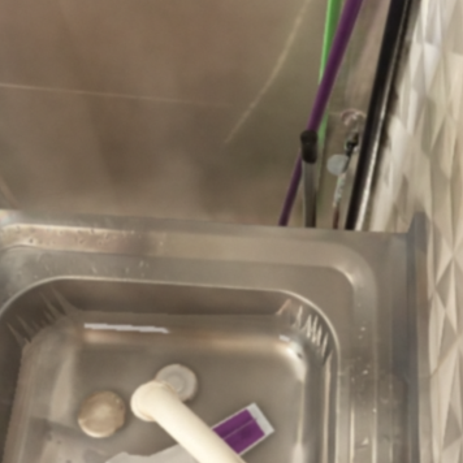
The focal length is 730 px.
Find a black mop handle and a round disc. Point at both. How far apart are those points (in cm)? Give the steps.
Black mop handle: pixel (397, 13), depth ≈ 89.4 cm
Round disc: pixel (104, 414), depth ≈ 89.4 cm
Difference in the image plane ≈ 60.7 cm
Depth difference = 89.4 - 89.4 = 0.0 cm
Straight-line distance = √(difference in the image plane² + depth difference²) = √(60.7² + 0.0²) = 60.7 cm
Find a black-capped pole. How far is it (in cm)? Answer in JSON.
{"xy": [310, 158], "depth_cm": 97.0}
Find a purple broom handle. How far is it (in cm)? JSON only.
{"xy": [316, 117], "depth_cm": 113.3}
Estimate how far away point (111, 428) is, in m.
0.889
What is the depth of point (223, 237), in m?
0.873
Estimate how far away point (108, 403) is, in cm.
90.0
